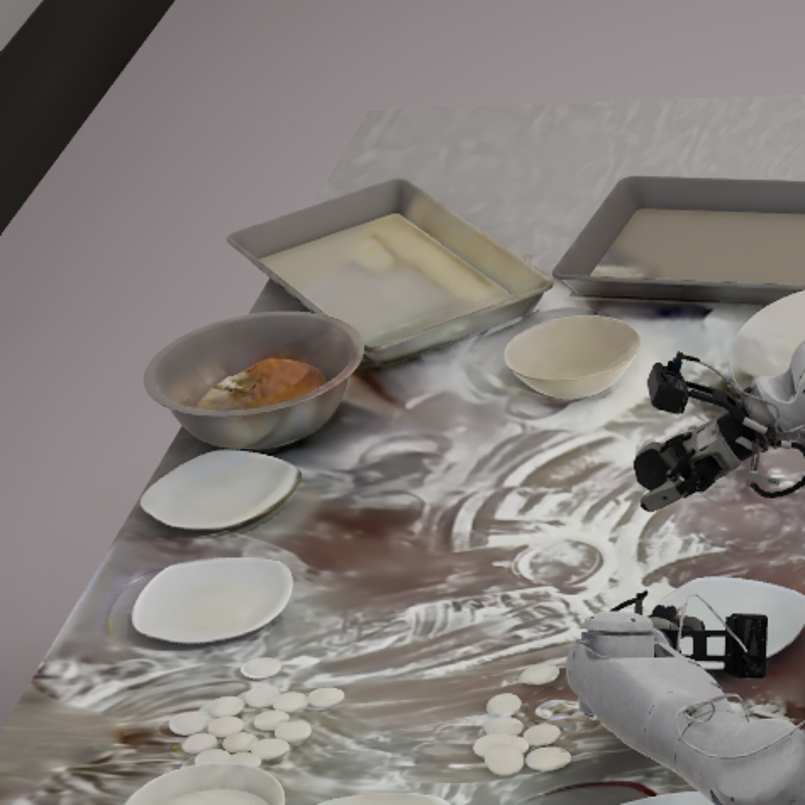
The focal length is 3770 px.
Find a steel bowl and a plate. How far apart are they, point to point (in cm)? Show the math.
Steel bowl: at (280, 380), depth ≈ 488.3 cm
Plate: at (222, 500), depth ≈ 469.8 cm
Gap across the image ≈ 16.2 cm
Depth gap = 488.3 − 469.8 = 18.5 cm
Straight-line distance = √(gap across the image² + depth gap²) = √(16.2² + 18.5²) = 24.6 cm
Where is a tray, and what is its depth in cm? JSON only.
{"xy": [351, 273], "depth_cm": 523.5}
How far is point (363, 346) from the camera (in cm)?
485.7
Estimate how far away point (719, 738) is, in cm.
364.0
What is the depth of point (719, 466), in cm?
422.9
